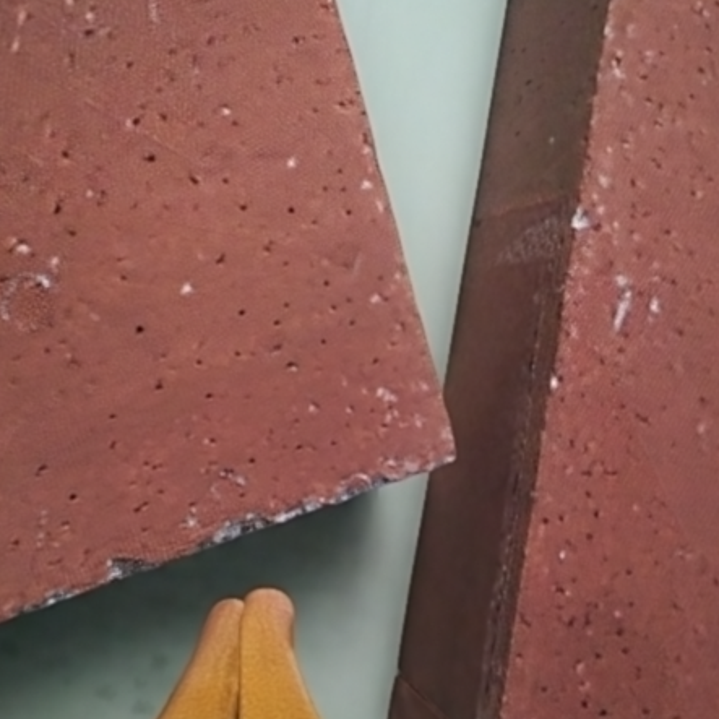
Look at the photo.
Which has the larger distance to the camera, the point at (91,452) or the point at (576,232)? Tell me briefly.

Probably the point at (576,232).

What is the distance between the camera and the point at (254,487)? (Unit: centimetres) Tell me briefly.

15.9 centimetres or so.

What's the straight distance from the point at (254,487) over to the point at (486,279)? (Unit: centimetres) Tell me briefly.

About 9.1 centimetres apart.

